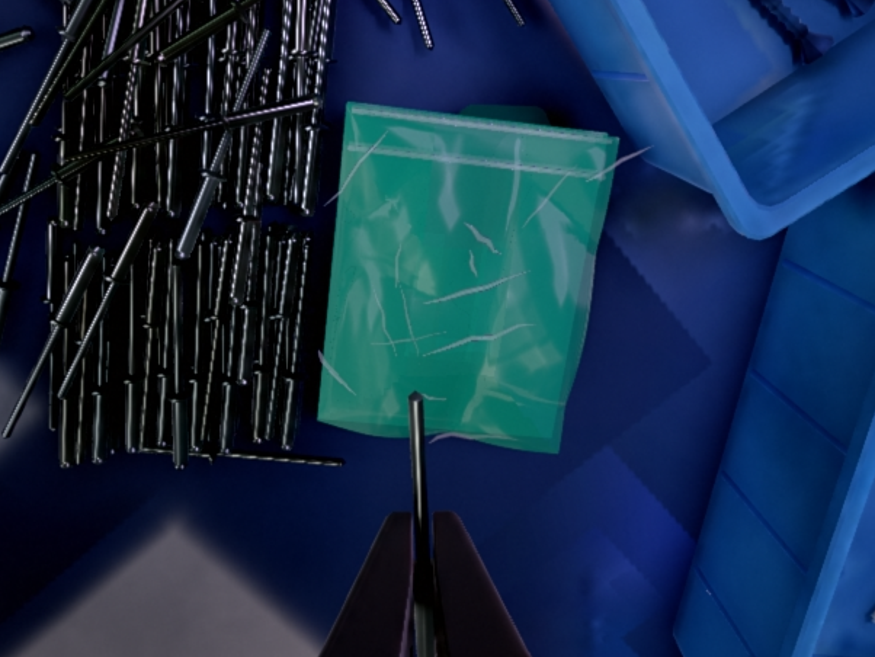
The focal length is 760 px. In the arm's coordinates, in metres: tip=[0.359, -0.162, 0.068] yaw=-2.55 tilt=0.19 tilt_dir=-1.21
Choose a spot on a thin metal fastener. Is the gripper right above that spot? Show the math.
Thin metal fastener: at (80, 7)
Going straight down, the gripper lands at: (410, 387)
Error right in the image ≈ -0.058 m
Error up in the image ≈ 0.073 m
Image right, in the arm's axes = (cos(yaw), sin(yaw)) = (cos(-2.55), sin(-2.55)) = (-0.830, -0.558)
Image up, in the arm's axes = (-sin(yaw), cos(yaw)) = (0.558, -0.830)
Move = error right * image right + error up * image up = -0.058 * (-0.830, -0.558) + 0.073 * (0.558, -0.830) = (0.089, -0.028) m
Target = tip + move = (0.359, -0.162) + (0.089, -0.028) = (0.448, -0.190) m
Distance to move = sqrt(0.089^2 + (-0.028)^2) = 0.093 m
Lined up (within 0.02 m)? 0.093 >= 0.02, so no
